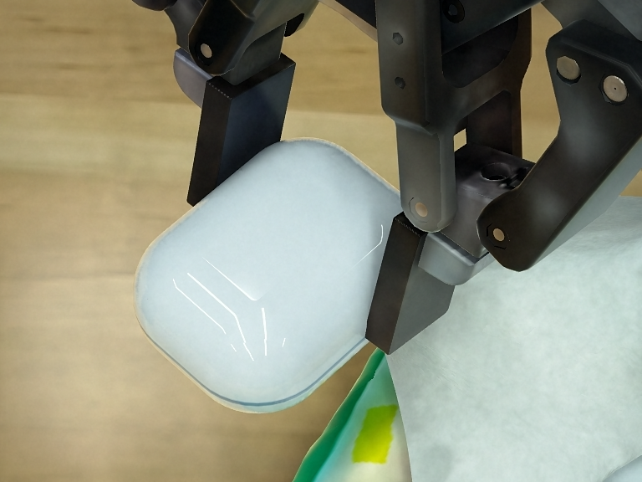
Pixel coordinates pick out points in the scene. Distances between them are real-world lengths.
(1) What's the as-the-crow-flies distance from the point at column 531, row 410 to the point at column 130, row 145?
Solution: About 17.0 centimetres.
(2) Which one is more in the foreground, the point at column 291, row 54 or the point at column 531, row 410?
Solution: I'd say the point at column 531, row 410.
(3) So how far away from us is the point at column 351, row 90 in this picture?
Solution: 60.7 centimetres from the camera.
